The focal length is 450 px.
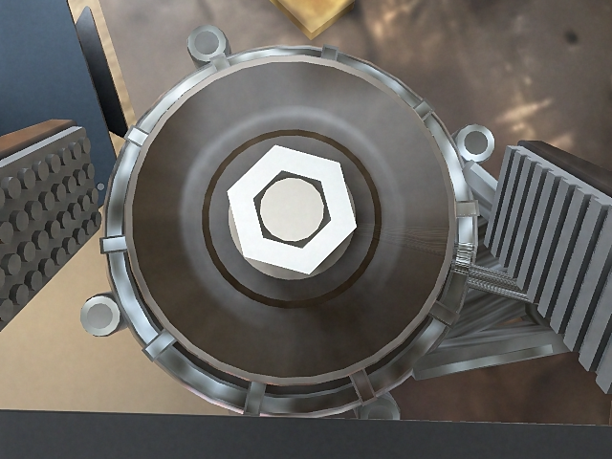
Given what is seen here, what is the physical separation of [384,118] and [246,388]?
9.2 centimetres

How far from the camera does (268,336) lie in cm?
10.4

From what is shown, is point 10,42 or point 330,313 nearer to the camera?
point 330,313

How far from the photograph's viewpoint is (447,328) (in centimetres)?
14.1

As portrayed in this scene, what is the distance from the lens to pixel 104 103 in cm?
82.7

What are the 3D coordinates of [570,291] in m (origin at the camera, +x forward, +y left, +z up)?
(0.067, -0.039, -0.009)

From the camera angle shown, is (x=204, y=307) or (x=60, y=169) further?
(x=204, y=307)

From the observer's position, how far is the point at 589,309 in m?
0.063

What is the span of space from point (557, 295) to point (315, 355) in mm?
52

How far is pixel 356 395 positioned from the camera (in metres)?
0.138

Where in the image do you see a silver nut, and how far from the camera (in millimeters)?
[304, 259], 84 millimeters

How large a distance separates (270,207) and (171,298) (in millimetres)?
35

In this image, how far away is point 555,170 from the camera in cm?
7.5

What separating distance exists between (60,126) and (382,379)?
0.109 m

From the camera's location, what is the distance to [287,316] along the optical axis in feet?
0.342

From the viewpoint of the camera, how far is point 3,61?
0.706m

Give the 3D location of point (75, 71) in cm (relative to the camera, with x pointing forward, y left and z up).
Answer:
(70.9, 36.2, 24.8)
